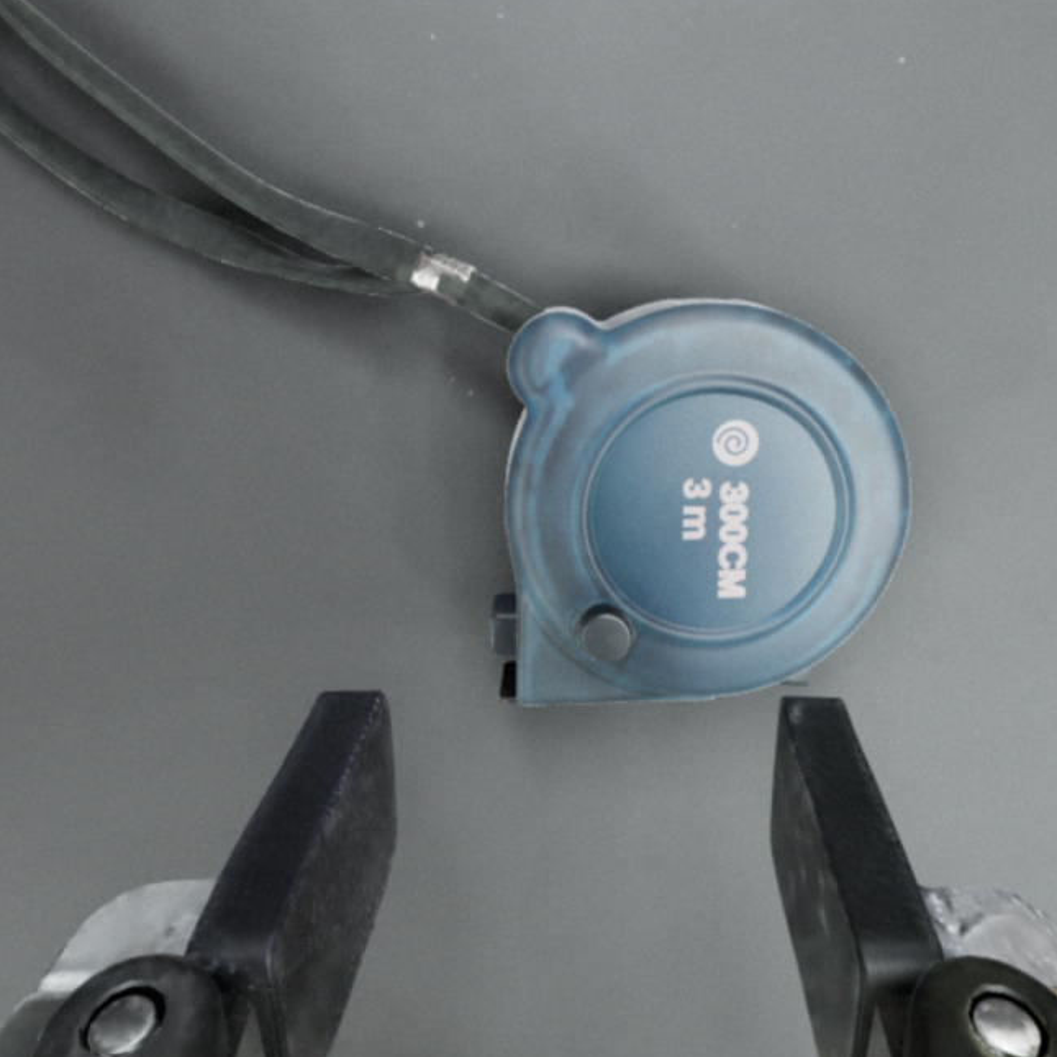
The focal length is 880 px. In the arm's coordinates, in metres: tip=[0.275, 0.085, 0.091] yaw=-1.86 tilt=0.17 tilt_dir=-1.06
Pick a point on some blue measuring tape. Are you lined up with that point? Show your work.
Blue measuring tape: pixel (733, 474)
Spot straight below the gripper: (561, 657)
Offset right in the picture ≈ 0.025 m
Offset up in the picture ≈ 0.028 m
Picture right, in the arm's axes = (cos(yaw), sin(yaw)) = (cos(-1.86), sin(-1.86)) = (-0.285, -0.958)
Picture up, in the arm's axes = (-sin(yaw), cos(yaw)) = (0.958, -0.285)
Move = offset right · picture right + offset up · picture up = 0.025 · (-0.285, -0.958) + 0.028 · (0.958, -0.285) = (0.020, -0.032) m
Goal = tip + move = (0.275, 0.085) + (0.020, -0.032) = (0.295, 0.053) m
Length of the move = √(0.020² + (-0.032)²) = 0.038 m
Lined up (within 0.02 m)? 0.038 ≥ 0.02, so no
